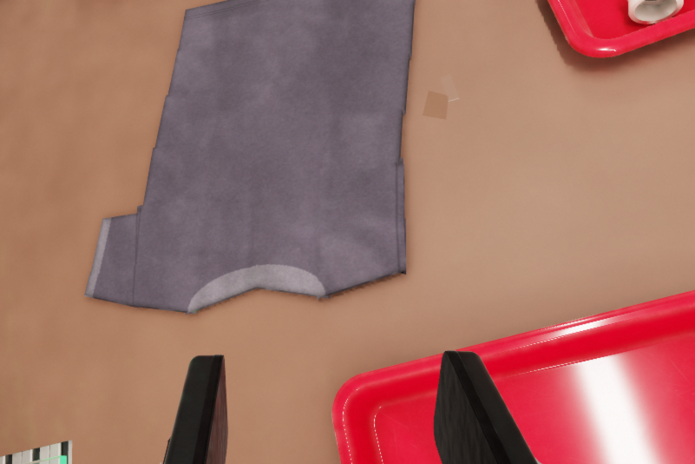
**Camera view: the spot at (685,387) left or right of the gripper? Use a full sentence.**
The spot at (685,387) is positioned to the gripper's right.

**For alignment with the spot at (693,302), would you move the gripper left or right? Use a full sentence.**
Measured against the claw, the spot at (693,302) lies right.

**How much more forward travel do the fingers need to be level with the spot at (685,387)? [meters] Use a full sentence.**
The gripper's remaining advance to be level with the spot at (685,387) is 0.264 m.

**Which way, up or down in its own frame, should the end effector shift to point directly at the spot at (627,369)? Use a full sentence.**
In the gripper frame, pointing straight at the spot at (627,369) requires the gripper to move down.

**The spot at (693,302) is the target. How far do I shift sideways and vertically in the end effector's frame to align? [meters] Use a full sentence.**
To center the spot at (693,302) on the tool axis, the gripper moves 0.293 m to the right and 0.136 m down.

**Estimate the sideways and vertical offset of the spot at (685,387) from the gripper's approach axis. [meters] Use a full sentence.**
The alignment correction needed for the spot at (685,387) in the gripper's own frame is 0.297 m to the right and 0.202 m down.

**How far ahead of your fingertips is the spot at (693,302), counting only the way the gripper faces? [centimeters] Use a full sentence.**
To be level with the spot at (693,302), the gripper must still advance 27.7 cm.

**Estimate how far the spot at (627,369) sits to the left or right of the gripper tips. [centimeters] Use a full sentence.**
Taken left-right from the claw, the spot at (627,369) is located 26.4 cm to the right.

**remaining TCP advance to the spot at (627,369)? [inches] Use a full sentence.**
The spot at (627,369) lies ahead of the gripper tips, along the gripper axis, by 11.2 in.

